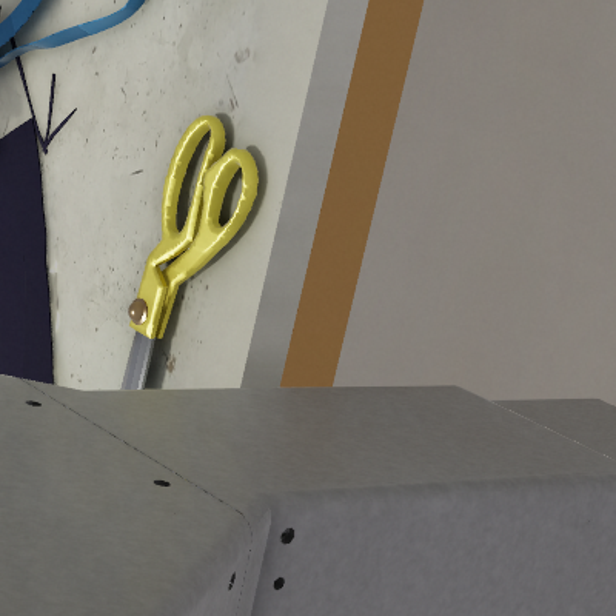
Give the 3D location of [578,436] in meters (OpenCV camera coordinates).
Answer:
(0.154, 0.073, 1.137)

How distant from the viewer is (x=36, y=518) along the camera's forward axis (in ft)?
2.60

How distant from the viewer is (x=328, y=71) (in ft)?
3.69

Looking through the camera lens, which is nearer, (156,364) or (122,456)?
(122,456)

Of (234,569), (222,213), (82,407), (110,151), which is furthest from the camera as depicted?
(110,151)

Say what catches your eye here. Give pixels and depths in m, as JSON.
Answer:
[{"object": "dark fabric strip", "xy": [11, 261], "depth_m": 1.336}, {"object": "yellow handled scissors", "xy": [160, 296], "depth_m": 1.196}]

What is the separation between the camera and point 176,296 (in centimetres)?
120.5

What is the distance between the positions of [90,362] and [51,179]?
12.7cm

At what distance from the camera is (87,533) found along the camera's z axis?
78.7 centimetres

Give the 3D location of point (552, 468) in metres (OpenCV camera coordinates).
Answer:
(0.125, 0.082, 1.021)

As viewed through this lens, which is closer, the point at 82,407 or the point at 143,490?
the point at 143,490

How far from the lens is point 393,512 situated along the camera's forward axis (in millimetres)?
928

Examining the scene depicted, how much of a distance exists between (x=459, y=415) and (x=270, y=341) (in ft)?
0.44

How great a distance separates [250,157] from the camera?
1148mm

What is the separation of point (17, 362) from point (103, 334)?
95mm

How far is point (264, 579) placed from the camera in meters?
0.89

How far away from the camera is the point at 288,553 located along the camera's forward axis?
0.89 metres

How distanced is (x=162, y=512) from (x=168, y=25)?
1.521 feet
